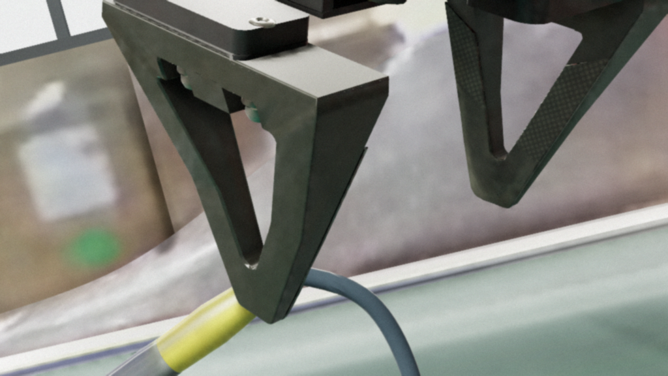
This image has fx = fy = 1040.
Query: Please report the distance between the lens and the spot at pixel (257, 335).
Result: 792 mm
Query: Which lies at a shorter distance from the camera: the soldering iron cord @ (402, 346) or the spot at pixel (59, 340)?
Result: The soldering iron cord @ (402, 346)
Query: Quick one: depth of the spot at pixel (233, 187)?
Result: 244 mm
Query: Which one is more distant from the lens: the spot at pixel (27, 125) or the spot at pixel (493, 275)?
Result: The spot at pixel (27, 125)
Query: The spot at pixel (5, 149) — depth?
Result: 919 mm
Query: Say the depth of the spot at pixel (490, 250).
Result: 824 mm
